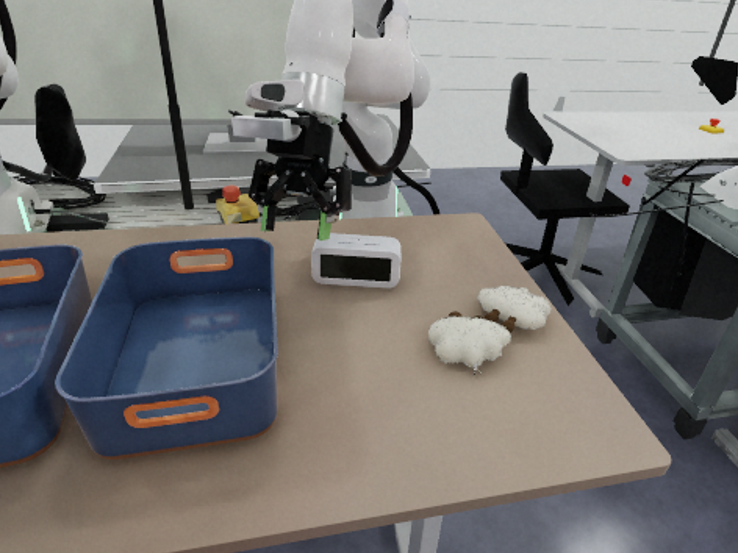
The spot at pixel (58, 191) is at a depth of 1358 millimetres.
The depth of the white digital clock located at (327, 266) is 752 millimetres.
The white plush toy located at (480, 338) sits 617 millimetres from the camera.
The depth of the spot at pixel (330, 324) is 694 millimetres.
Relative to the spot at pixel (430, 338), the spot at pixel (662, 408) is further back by 1077 millimetres.
